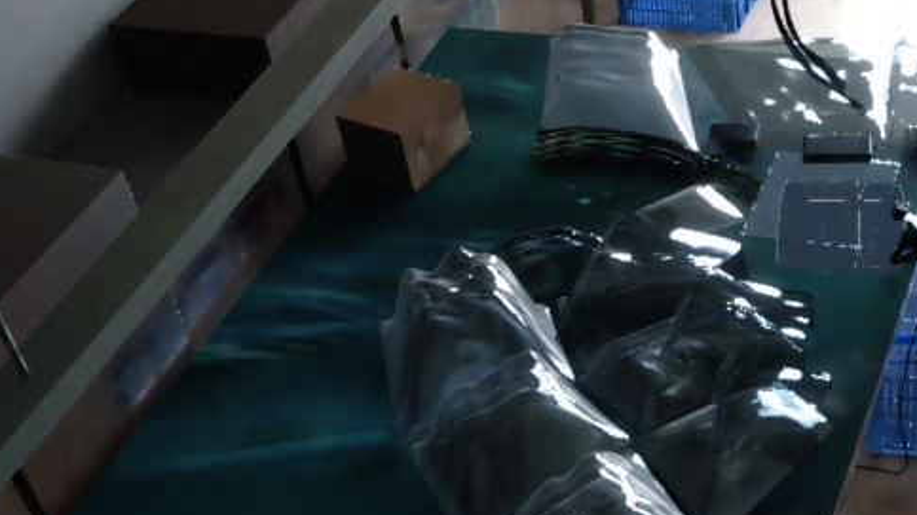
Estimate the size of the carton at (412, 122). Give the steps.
Real size ≈ 34.4 cm
Edge pixels: (351, 174), (459, 84)
Size in pixels = √((459 − 351)² + (174 − 84)²) = 141 px
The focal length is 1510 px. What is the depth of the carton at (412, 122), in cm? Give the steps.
Distance = focal length × real size / size in pixels = 1510 × 34.4 / 141 = 368.4 cm
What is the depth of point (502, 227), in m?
3.44
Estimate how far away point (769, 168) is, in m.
3.46
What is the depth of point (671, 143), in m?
3.49
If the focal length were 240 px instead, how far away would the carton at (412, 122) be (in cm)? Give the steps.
Distance = focal length × real size / size in pixels = 240 × 34.4 / 141 = 58.6 cm
